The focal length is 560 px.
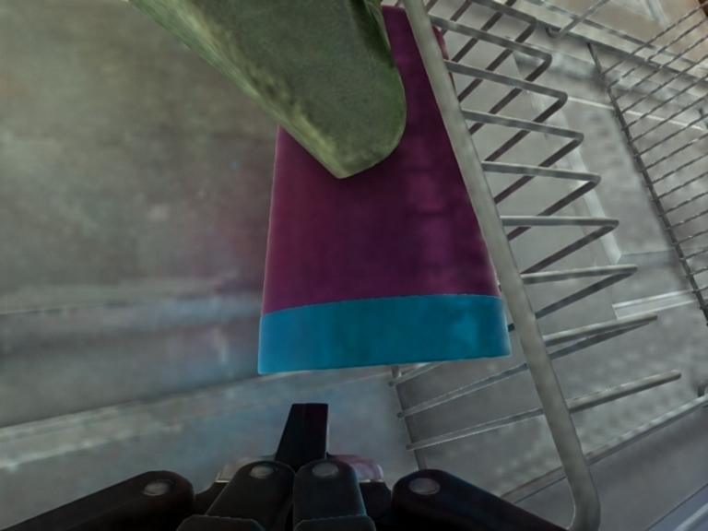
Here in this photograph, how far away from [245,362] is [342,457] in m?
0.099

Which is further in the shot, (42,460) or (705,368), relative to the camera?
(705,368)

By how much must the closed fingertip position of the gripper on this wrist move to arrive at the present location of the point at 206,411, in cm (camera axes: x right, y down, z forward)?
(-4.0, 0.3, 4.0)

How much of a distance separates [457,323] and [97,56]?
0.177 metres

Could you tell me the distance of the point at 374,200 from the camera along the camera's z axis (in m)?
0.150

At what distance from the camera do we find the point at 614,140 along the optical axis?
18.35 inches

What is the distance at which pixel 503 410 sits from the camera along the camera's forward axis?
0.892 ft

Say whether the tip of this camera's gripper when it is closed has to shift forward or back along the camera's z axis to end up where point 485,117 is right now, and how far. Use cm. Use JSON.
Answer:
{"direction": "back", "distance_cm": 2.1}

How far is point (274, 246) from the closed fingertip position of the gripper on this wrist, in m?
0.056

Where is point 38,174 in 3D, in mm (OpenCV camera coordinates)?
(-108, -31, 190)

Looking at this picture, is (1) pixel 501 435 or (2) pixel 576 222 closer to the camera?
(2) pixel 576 222

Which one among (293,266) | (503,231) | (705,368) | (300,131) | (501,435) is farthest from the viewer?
(705,368)

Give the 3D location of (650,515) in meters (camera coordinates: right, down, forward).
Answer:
(0.164, 0.138, 0.308)

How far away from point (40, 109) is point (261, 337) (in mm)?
119

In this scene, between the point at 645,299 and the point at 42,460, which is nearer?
the point at 42,460

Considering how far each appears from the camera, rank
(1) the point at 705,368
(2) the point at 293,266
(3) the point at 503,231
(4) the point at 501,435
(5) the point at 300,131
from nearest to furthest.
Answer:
(3) the point at 503,231
(5) the point at 300,131
(2) the point at 293,266
(4) the point at 501,435
(1) the point at 705,368

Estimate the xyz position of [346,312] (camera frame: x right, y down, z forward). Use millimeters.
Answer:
(-2, 12, 143)

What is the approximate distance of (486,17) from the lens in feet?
1.343

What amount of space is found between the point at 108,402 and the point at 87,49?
136 mm

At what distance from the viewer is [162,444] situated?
0.179 meters

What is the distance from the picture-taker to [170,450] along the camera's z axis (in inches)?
7.06

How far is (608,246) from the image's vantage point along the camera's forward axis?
0.403 metres

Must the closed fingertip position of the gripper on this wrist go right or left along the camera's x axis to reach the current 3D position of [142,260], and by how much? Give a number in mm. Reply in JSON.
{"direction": "left", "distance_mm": 65}

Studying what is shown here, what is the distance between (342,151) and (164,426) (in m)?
0.112

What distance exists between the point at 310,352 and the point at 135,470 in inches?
2.91

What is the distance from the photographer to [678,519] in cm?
41.8

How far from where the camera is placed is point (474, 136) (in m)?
0.343
